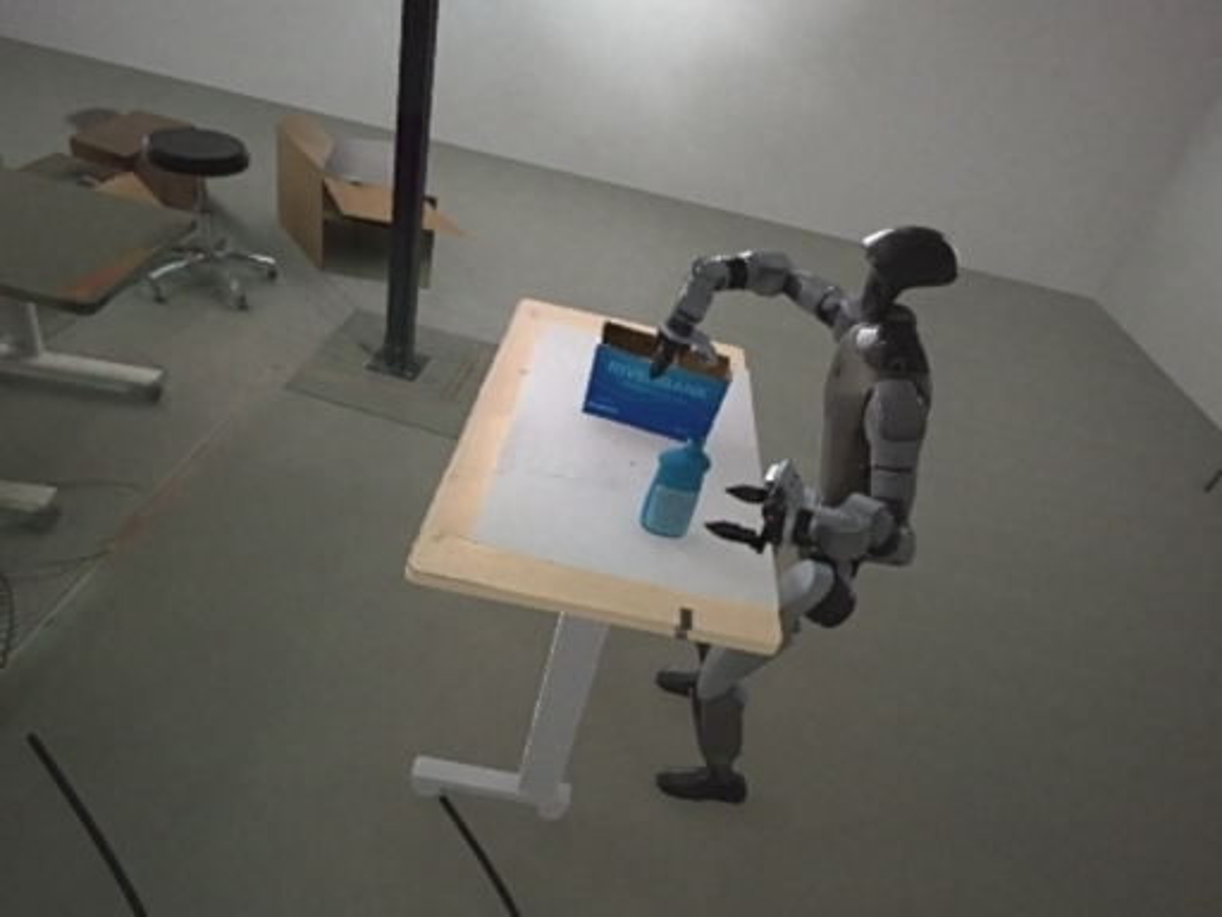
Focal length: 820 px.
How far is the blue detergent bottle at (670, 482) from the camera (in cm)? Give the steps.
Physical size ≈ 7.6 cm
Endpoints: (654, 477), (698, 493)
Apparent size = √((698 - 654)² + (493 - 477)²) = 47 px
Depth = focal length × physical size / apparent size = 820 × 7.6 / 47 = 132.6 cm
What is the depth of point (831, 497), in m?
1.405
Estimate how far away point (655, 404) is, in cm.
155.6
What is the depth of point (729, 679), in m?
1.539
